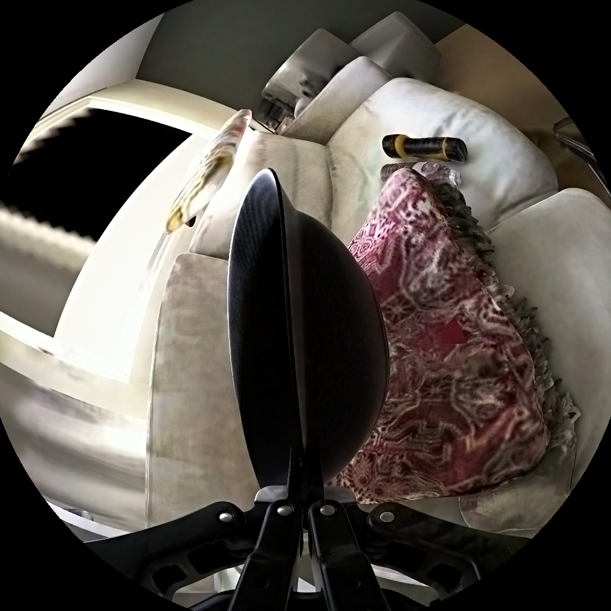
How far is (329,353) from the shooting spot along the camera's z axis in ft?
0.365

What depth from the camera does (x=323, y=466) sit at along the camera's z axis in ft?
0.353

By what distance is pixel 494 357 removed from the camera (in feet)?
0.541

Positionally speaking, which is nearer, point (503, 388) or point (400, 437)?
point (503, 388)

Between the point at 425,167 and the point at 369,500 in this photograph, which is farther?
the point at 425,167

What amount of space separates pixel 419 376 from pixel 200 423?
0.344 metres

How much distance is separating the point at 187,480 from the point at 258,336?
29.5 cm

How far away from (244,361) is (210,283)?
0.909 ft

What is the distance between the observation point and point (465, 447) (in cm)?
14.2

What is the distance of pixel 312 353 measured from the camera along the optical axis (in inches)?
4.06

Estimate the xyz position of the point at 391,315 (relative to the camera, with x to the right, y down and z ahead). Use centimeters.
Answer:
(10.7, 1.2, 26.4)

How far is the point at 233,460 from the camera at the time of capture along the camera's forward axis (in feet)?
0.992

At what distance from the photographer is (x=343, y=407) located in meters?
0.114

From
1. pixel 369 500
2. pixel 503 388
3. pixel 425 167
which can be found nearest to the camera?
pixel 503 388

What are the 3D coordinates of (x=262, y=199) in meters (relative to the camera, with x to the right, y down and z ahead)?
(-0.032, -0.078, 0.150)

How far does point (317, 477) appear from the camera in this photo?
0.070m

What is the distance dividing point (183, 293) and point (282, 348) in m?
0.289
